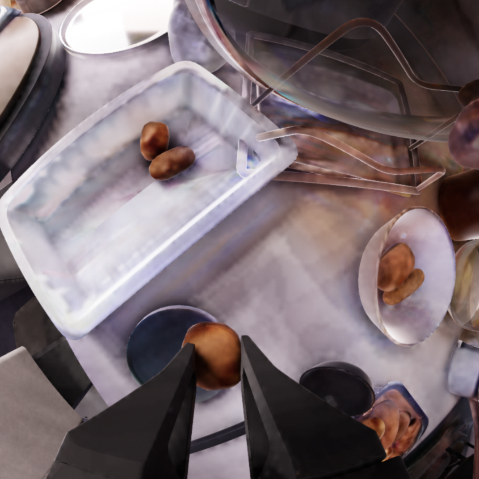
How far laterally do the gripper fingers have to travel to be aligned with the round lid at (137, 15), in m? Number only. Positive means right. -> -0.107
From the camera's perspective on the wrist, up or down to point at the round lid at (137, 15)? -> up
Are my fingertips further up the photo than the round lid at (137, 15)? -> no
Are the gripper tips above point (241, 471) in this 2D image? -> yes
